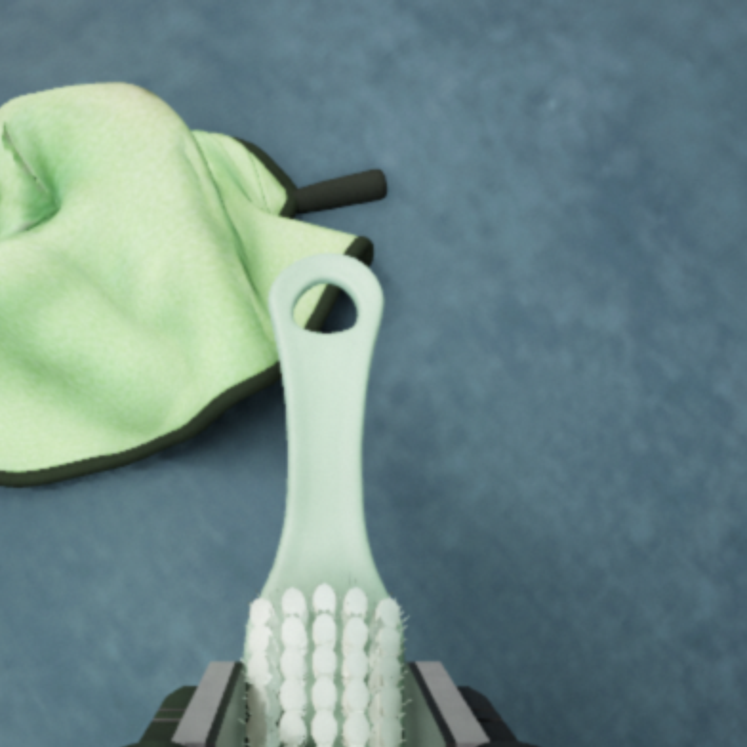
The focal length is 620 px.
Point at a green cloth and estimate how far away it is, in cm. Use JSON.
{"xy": [136, 242], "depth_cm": 23.8}
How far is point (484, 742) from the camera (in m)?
0.089
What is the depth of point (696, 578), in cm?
25.5
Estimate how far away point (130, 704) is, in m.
0.252
